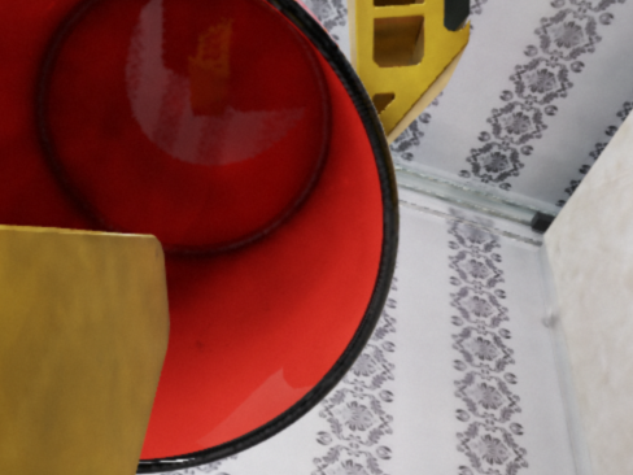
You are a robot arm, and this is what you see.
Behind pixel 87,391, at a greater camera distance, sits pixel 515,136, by 786 mm.
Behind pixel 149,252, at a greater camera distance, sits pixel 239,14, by 88 mm.
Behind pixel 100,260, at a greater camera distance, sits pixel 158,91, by 109 mm.
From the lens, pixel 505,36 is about 767 mm away.
